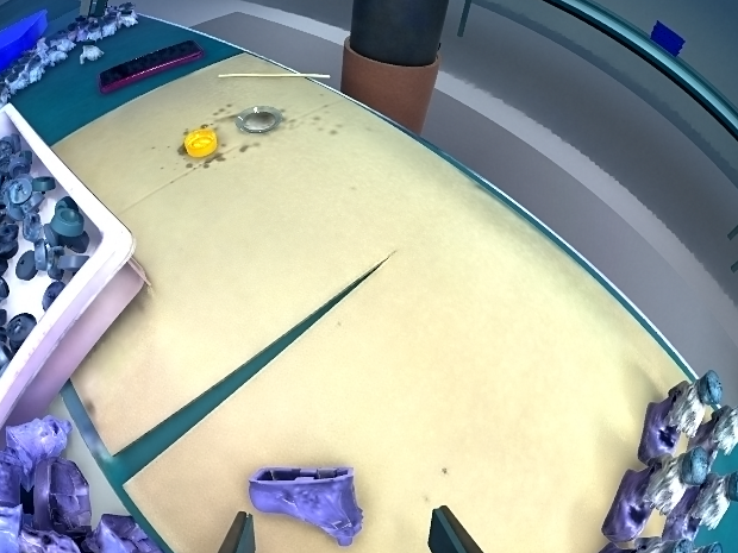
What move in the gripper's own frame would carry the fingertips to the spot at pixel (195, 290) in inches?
4.1 inches left, 4.3 inches up, 5.0 inches forward
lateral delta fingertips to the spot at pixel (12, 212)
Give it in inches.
12.4 inches left
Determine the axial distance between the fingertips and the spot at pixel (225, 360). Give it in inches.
about 4.0 inches
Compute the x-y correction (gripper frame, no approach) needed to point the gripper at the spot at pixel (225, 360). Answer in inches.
2.9 inches left, 2.4 inches up
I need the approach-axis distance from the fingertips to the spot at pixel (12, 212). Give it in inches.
about 5.0 inches
